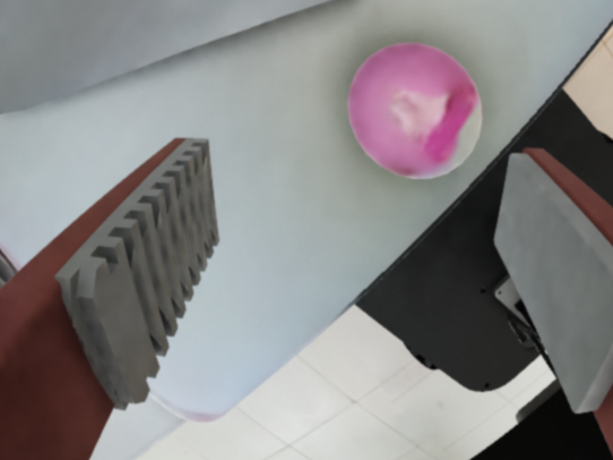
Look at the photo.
the red onion at pixel (424, 91) forward distance from tips along the gripper's axis: 68 millimeters
finger alignment to the red onion at pixel (424, 91): 22 millimeters right, 3 millimeters up
